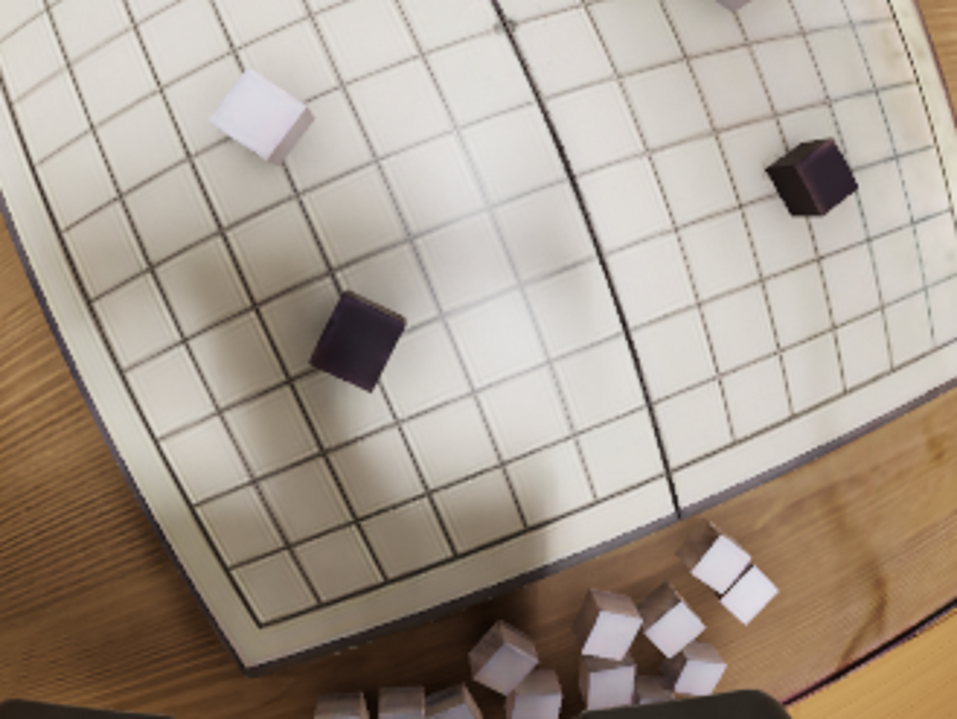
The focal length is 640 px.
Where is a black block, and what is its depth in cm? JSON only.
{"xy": [365, 353], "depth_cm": 9.6}
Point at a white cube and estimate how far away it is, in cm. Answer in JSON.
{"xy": [269, 138], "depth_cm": 8.5}
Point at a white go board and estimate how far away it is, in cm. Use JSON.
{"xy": [461, 48], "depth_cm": 9.0}
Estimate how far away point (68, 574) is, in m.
0.14
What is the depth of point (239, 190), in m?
0.10
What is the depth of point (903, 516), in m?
0.14
